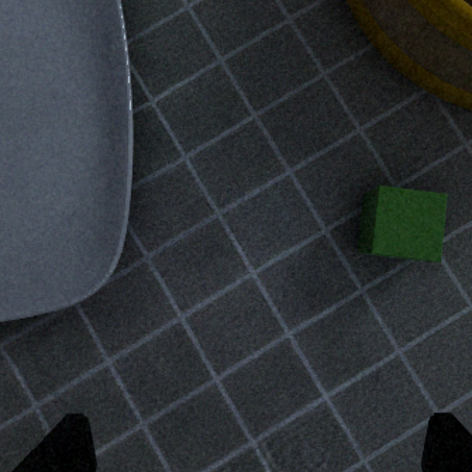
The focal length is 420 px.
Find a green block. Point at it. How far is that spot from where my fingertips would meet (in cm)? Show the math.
Where the fingertips would meet: at (259, 438), depth ≈ 11.6 cm
Green block: at (419, 234), depth ≈ 20.1 cm
Forward = object depth - fingertip depth = 20.1 - 11.6 = 8.5 cm
Right of the fingertips ≈ 7.7 cm
Down from the fingertips ≈ -5.3 cm
Total distance = √(forward² + right² + down²) = √(8.5² + 7.7² + (-5.3)²) = 12.6 cm
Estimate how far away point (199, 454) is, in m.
0.23
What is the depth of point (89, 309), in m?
0.24
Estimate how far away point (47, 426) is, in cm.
23.2
